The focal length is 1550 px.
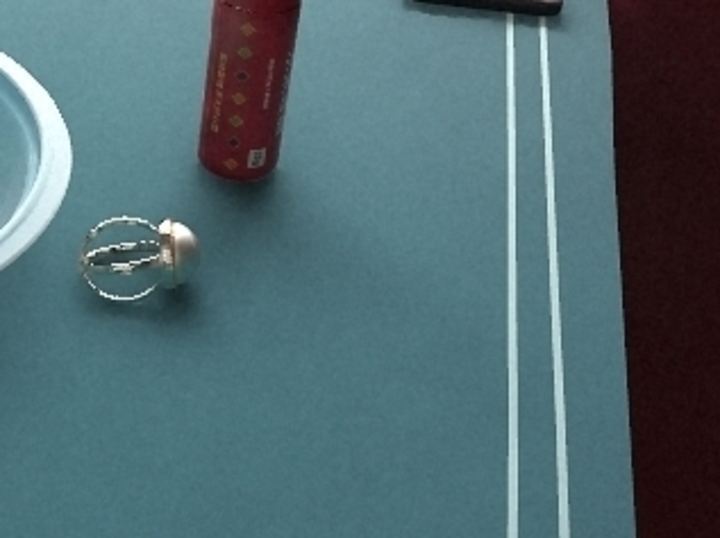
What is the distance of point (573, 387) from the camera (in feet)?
1.789

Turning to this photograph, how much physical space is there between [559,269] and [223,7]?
160mm

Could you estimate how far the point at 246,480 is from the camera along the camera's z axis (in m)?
0.481

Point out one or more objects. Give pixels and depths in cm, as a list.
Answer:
- red cylindrical container [241, 112]: 59.4 cm

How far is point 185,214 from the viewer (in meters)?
0.590

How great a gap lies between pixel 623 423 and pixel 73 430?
0.184m

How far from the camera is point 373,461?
0.498m

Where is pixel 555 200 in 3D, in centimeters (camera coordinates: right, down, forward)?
(7.8, -2.7, 64.0)

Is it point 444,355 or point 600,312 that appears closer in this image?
point 444,355

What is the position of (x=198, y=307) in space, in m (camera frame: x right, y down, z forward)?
(-0.057, 0.014, 0.546)

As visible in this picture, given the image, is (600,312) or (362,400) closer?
(362,400)

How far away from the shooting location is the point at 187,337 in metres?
0.532

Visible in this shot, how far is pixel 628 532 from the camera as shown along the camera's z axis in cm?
49.2

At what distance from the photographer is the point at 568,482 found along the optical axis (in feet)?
1.659

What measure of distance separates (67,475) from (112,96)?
0.230 m

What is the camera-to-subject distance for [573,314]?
1.900 ft

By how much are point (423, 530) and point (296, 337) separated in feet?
0.312
